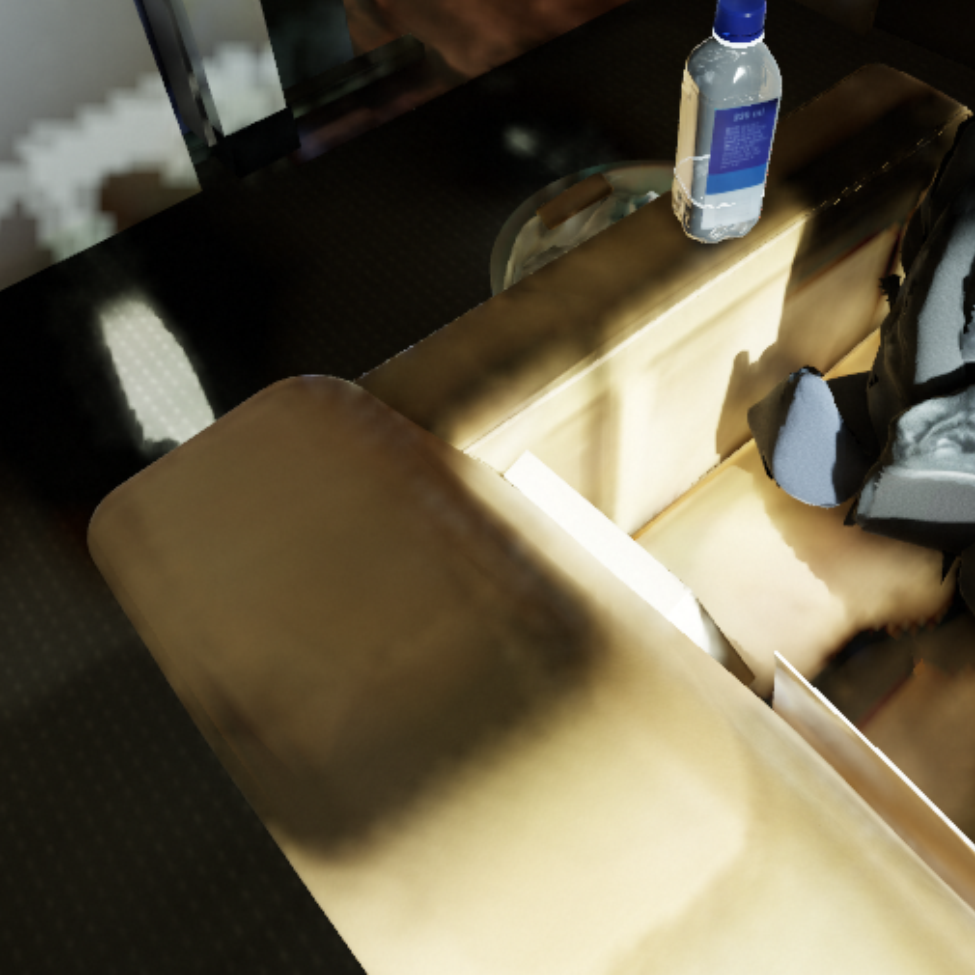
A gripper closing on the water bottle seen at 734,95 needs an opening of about 6.7 centimetres.
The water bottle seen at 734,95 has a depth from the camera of 65.2 centimetres.
